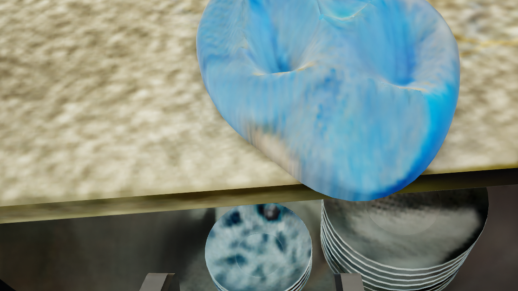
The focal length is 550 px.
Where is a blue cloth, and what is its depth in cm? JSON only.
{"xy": [357, 129], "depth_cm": 20.7}
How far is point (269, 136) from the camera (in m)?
0.222
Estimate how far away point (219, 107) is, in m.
0.239
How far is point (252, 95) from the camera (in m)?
0.215
